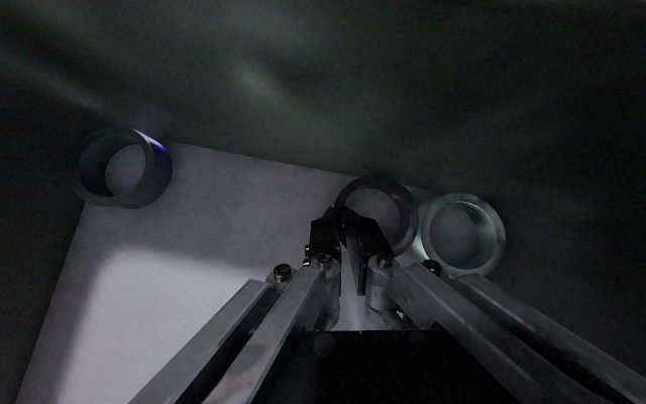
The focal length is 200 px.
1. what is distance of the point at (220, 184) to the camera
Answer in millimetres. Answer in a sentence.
From where the picture was taken, the point at (220, 184) is about 140 mm away.
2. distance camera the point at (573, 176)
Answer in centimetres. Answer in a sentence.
The point at (573, 176) lies at roughly 8.8 cm from the camera.
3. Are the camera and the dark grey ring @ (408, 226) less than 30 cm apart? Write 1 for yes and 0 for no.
1
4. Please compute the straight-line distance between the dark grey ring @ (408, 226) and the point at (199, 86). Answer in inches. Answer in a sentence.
Measured in 3D, the distance from the dark grey ring @ (408, 226) to the point at (199, 86) is 4.9 in.
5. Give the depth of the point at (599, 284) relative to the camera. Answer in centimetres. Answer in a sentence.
The camera sees the point at (599, 284) at a depth of 8.3 cm.
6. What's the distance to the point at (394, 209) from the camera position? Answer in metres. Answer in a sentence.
The distance from the camera to the point at (394, 209) is 0.140 m.
